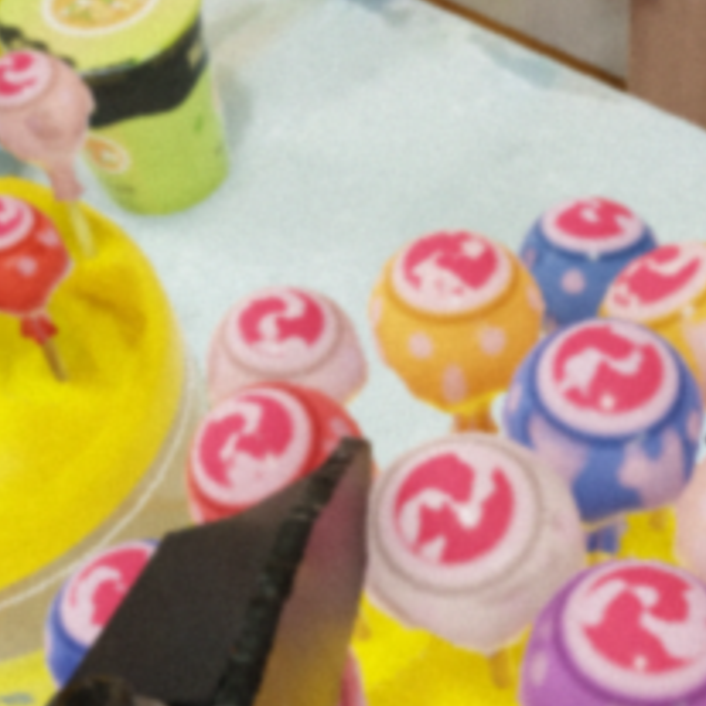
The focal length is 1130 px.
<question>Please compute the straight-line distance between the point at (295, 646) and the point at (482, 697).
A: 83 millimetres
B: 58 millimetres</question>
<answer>A</answer>
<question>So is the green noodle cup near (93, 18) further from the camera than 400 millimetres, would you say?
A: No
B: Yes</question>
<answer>B</answer>
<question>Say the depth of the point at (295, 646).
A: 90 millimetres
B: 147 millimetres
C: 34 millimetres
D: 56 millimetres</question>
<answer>A</answer>
